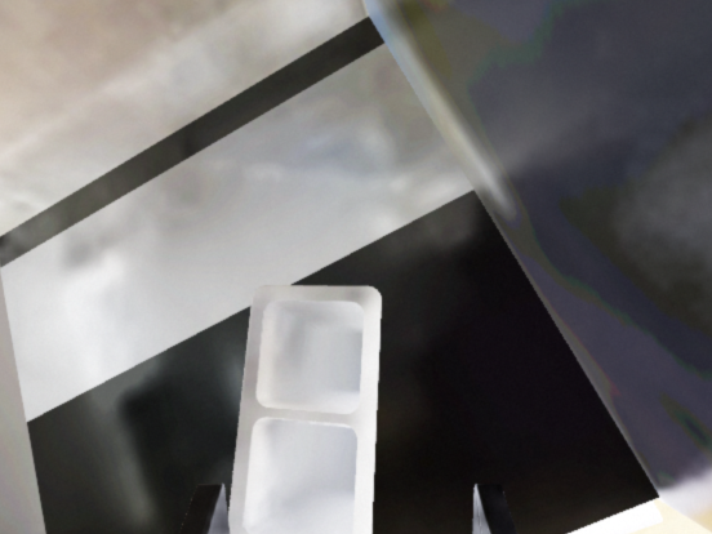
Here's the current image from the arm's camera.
Operator: Would the ice tray at pixel <288, 470> be more than 5.8 inches from the camera in this shot? Answer yes or no.
Robot: Yes
Operator: Which one is more distant from the lens: the spot at <307, 391> or the spot at <372, 342>?
Robot: spot at <307, 391>
Operator: Tell me if the spot at <330, 378> is nearer to the camera than 4.8 inches. Answer yes or no.
Robot: No
Operator: Taking depth into account, what's the distance between the spot at <262, 377> and the ice tray at pixel <288, 470> (inches)? Number only.
Robot: 1.8
Operator: Range to the spot at <262, 377> (inches)? Number only.
Robot: 6.8
Operator: From the camera, how far is the spot at <274, 443> (inches)? Number only.
Robot: 7.0
Operator: depth from camera for the spot at <286, 528>
In inches, please. Number only.
Robot: 6.4
Operator: How far away from the viewer does the spot at <268, 493> sit (inches)? Number only.
Robot: 6.8
